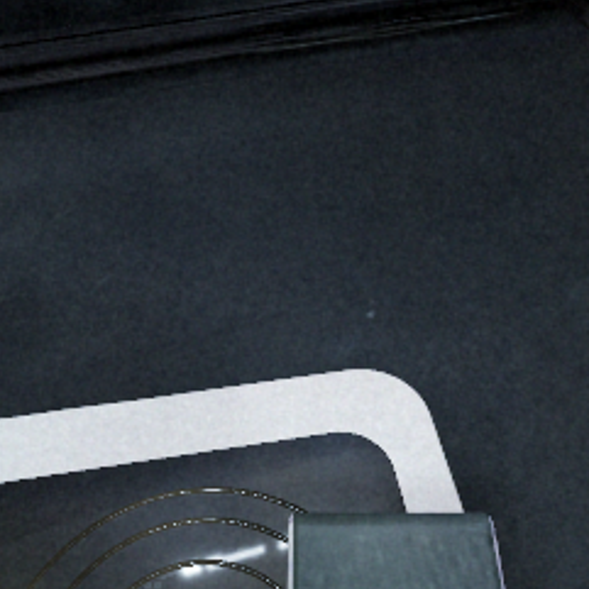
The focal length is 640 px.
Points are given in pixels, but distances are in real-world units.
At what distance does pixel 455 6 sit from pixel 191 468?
13.16 inches

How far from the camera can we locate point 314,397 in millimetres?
179

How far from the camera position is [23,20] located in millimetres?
407

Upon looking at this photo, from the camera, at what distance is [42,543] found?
15.0 cm

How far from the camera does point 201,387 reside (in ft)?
0.733

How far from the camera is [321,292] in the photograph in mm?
255

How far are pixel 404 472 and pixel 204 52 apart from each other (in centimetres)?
27.8

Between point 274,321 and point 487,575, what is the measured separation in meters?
0.190

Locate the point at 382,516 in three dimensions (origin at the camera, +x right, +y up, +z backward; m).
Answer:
(0.009, -0.022, -0.061)

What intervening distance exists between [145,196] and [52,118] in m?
0.078

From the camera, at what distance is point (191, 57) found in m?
0.368

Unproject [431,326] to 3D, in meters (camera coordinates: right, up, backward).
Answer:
(0.051, -0.013, -0.242)

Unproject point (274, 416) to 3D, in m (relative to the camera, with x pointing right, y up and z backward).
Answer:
(-0.005, -0.034, -0.175)

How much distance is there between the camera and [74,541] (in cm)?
15.0

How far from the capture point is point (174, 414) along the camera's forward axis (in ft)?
0.576

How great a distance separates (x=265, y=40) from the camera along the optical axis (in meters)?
0.378
